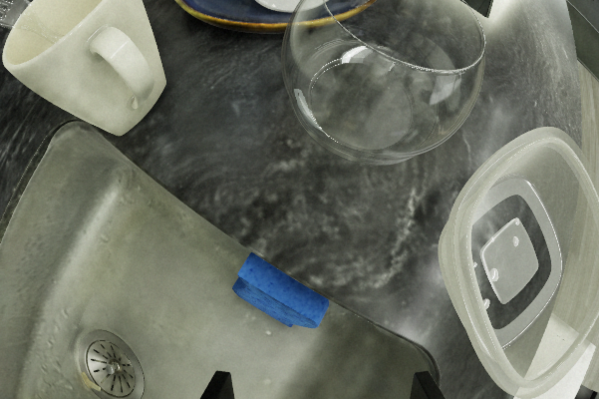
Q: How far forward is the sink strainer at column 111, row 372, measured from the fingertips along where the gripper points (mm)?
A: 132 millimetres.
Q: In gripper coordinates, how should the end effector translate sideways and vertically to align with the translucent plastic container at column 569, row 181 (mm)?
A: Right 213 millimetres; up 105 millimetres.
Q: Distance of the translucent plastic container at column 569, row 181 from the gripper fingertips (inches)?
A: 9.6 inches.
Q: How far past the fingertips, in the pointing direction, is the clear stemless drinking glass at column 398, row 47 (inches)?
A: 3.0 inches.
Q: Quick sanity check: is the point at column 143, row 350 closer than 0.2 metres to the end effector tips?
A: No.
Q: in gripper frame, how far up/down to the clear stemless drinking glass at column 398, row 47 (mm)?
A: Up 213 millimetres.
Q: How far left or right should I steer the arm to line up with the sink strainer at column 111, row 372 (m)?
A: Left 0.278 metres.
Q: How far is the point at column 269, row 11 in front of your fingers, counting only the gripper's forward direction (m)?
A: 0.088 metres.
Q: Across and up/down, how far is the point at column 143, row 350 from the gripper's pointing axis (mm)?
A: Left 220 millimetres; down 100 millimetres.
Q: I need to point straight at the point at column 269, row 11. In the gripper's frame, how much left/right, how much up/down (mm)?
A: Left 46 millimetres; up 257 millimetres.
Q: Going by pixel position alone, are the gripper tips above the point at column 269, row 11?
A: No.
